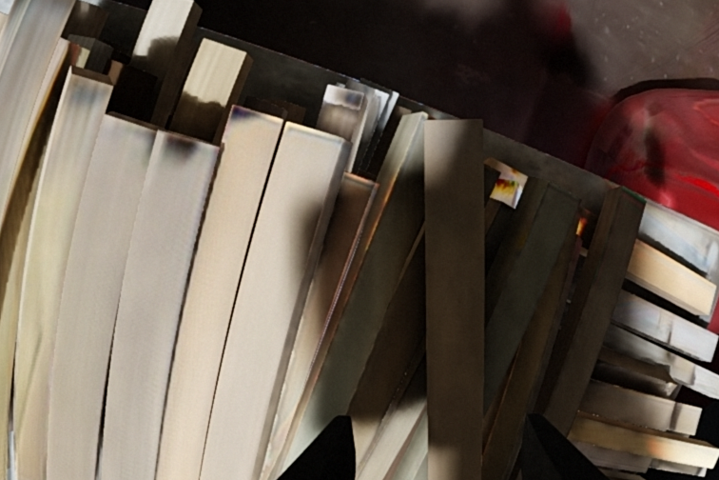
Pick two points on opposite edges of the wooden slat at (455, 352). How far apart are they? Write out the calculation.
Physical span ≈ 1.6 cm
Edges: (426, 352), (484, 352)
Apparent span = 484 - 426 = 58 px
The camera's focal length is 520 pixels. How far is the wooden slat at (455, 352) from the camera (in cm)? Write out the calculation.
Distance = focal length × physical span / apparent span = 520 × 1.6 / 58 = 14.3 cm
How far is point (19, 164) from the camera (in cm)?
11.2
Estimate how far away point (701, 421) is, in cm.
42.4
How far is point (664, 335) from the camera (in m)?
0.239
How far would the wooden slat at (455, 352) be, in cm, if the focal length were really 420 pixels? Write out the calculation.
Distance = focal length × physical span / apparent span = 420 × 1.6 / 58 = 11.6 cm
